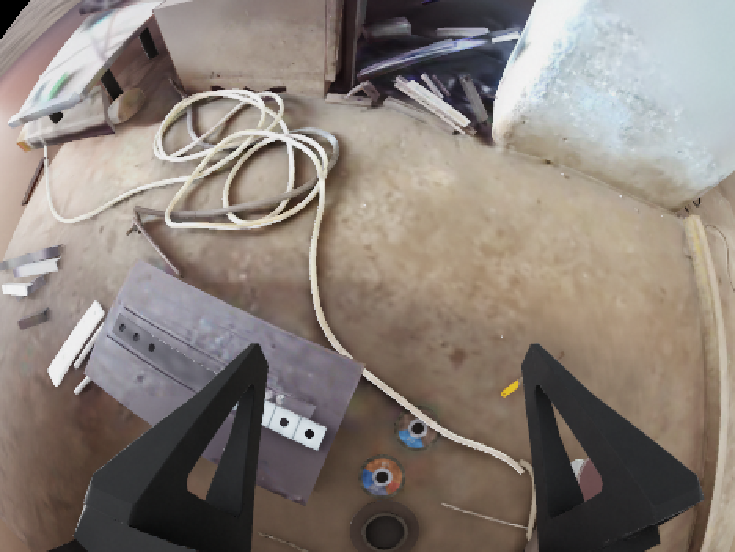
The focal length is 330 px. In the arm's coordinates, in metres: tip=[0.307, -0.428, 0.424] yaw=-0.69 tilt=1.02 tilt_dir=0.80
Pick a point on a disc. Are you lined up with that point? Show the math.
Disc: at (376, 472)
Going straight down, the gripper lands at: (362, 385)
Gap right in the image ≈ 0.021 m
Gap up in the image ≈ -0.133 m
Image right, in the arm's axes = (cos(yaw), sin(yaw)) = (cos(-0.69), sin(-0.69)) = (0.771, -0.637)
Image up, in the arm's axes = (-sin(yaw), cos(yaw)) = (0.637, 0.771)
Move = gap right × image right + gap up × image up = 0.021 × (0.771, -0.637) + (-0.133) × (0.637, 0.771) = (-0.069, -0.116) m
New position = tip + move = (0.307, -0.428) + (-0.069, -0.116) = (0.238, -0.544) m
Distance to move = √((-0.069)² + (-0.116)²) = 0.135 m
Lined up (within 0.02 m)? 0.135 ≥ 0.02, so no
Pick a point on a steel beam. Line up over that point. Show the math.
Steel beam: at (124, 371)
Going straight down, the gripper lands at: (362, 385)
Gap right in the image ≈ -0.343 m
Gap up in the image ≈ -0.009 m (measured parallel to the ground, though from here the point appears above the landing spot)
Image right, in the arm's axes = (cos(yaw), sin(yaw)) = (cos(-0.69), sin(-0.69)) = (0.771, -0.637)
Image up, in the arm's axes = (-sin(yaw), cos(yaw)) = (0.637, 0.771)
Move = gap right × image right + gap up × image up = -0.343 × (0.771, -0.637) + (-0.009) × (0.637, 0.771) = (-0.270, 0.212) m
New position = tip + move = (0.307, -0.428) + (-0.270, 0.212) = (0.037, -0.216) m
Distance to move = √((-0.270)² + 0.212²) = 0.343 m
Lined up to begin with (within 0.02 m)? 0.343 ≥ 0.02, so no
